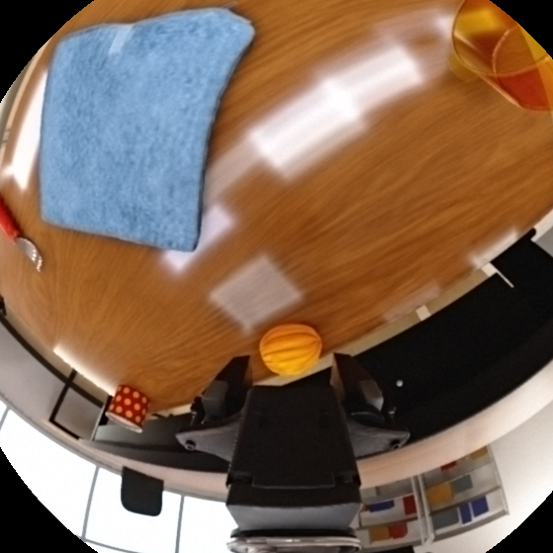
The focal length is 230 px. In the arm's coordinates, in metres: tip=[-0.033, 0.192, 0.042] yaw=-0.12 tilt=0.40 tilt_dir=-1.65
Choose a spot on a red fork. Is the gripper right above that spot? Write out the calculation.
Red fork: pixel (31, 247)
Where the gripper would land: (291, 314)
Gap right in the image ≈ -0.271 m
Gap up in the image ≈ 0.078 m
Image right, in the arm's axes = (cos(yaw), sin(yaw)) = (cos(-0.12), sin(-0.12)) = (0.993, -0.120)
Image up, in the arm's axes = (-sin(yaw), cos(yaw)) = (0.120, 0.993)
Move = gap right × image right + gap up × image up = -0.271 × (0.993, -0.120) + 0.078 × (0.120, 0.993) = (-0.260, 0.110) m
Goal = tip + move = (-0.033, 0.192) + (-0.260, 0.110) = (-0.293, 0.302) m
Distance to move = √((-0.260)² + 0.110²) = 0.282 m
Lined up (within 0.02 m)? 0.282 ≥ 0.02, so no
